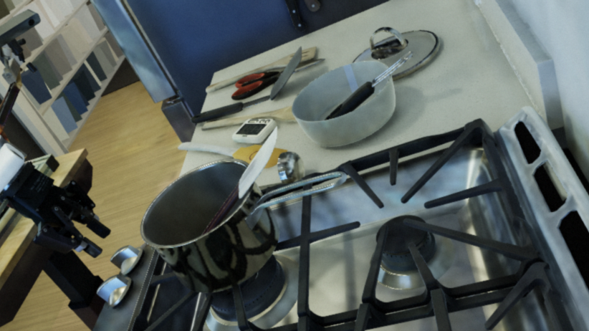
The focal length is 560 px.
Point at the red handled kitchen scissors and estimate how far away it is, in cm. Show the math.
Position in the image: (261, 82)
Opposite edges: (233, 94), (277, 71)
Size in the image = √((277 − 233)² + (94 − 71)²) = 50 px
Real size ≈ 11.4 cm
Depth = focal length × real size / size in the image = 560 × 11.4 / 50 = 127.7 cm
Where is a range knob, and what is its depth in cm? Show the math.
Position in the image: (127, 262)
Opposite edges: (118, 267), (139, 246)
Size in the image = √((139 − 118)² + (267 − 246)²) = 30 px
Real size ≈ 5.1 cm
Depth = focal length × real size / size in the image = 560 × 5.1 / 30 = 95.2 cm
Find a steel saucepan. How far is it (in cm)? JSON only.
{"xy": [195, 203], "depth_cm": 83.3}
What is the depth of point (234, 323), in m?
0.780
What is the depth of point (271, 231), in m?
0.735
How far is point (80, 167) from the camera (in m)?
1.568
